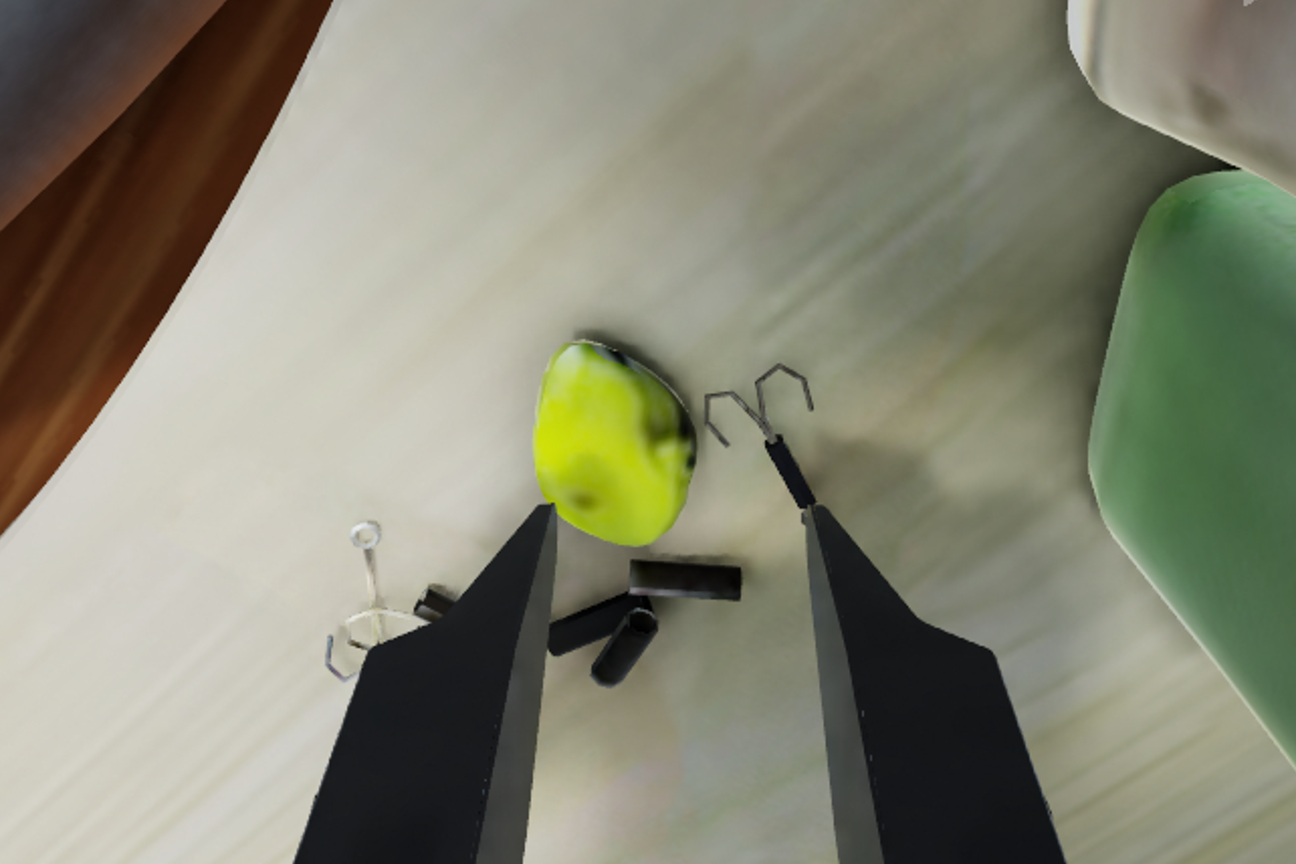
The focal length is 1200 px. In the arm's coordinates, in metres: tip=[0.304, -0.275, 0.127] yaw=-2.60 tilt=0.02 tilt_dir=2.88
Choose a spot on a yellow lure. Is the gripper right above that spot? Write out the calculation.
Yellow lure: pixel (640, 441)
Going straight down, the gripper lands at: (678, 380)
Gap right in the picture: about -0.004 m
Gap up in the picture: about -0.003 m
Picture right, in the arm's axes = (cos(yaw), sin(yaw)) = (cos(-2.60), sin(-2.60)) = (-0.857, -0.516)
Picture up, in the arm's axes = (-sin(yaw), cos(yaw)) = (0.516, -0.857)
Move = gap right * picture right + gap up * picture up = -0.004 * (-0.857, -0.516) + (-0.003) * (0.516, -0.857) = (0.002, 0.005) m
New position = tip + move = (0.304, -0.275) + (0.002, 0.005) = (0.306, -0.270) m
Length of the move = sqrt(0.002^2 + 0.005^2) = 0.005 m
Lined up (within 0.02 m)? 0.005 < 0.02, so yes
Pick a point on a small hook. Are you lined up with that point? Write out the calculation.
Small hook: pixel (772, 447)
Going straight down, the gripper lands at: (678, 380)
Gap right in the picture: about 0.014 m
Gap up in the picture: about -0.008 m
Picture right, in the arm's axes = (cos(yaw), sin(yaw)) = (cos(-2.60), sin(-2.60)) = (-0.857, -0.516)
Picture up, in the arm's axes = (-sin(yaw), cos(yaw)) = (0.516, -0.857)
Move = gap right * picture right + gap up * picture up = 0.014 * (-0.857, -0.516) + (-0.008) * (0.516, -0.857) = (-0.016, 0.000) m
New position = tip + move = (0.304, -0.275) + (-0.016, 0.000) = (0.288, -0.275) m
Length of the move = sqrt((-0.016)^2 + 0.000^2) = 0.016 m
Lined up (within 0.02 m)? 0.016 < 0.02, so yes
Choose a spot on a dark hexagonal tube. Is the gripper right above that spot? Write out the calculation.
Dark hexagonal tube: pixel (655, 580)
Going straight down, the gripper lands at: (678, 380)
Gap right in the picture: about -0.003 m
Gap up in the picture: about -0.030 m
Picture right, in the arm's axes = (cos(yaw), sin(yaw)) = (cos(-2.60), sin(-2.60)) = (-0.857, -0.516)
Picture up, in the arm's axes = (-sin(yaw), cos(yaw)) = (0.516, -0.857)
Move = gap right * picture right + gap up * picture up = -0.003 * (-0.857, -0.516) + (-0.030) * (0.516, -0.857) = (-0.013, 0.027) m
New position = tip + move = (0.304, -0.275) + (-0.013, 0.027) = (0.291, -0.248) m
Length of the move = sqrt((-0.013)^2 + 0.027^2) = 0.030 m
Lined up (within 0.02 m)? 0.030 >= 0.02, so no
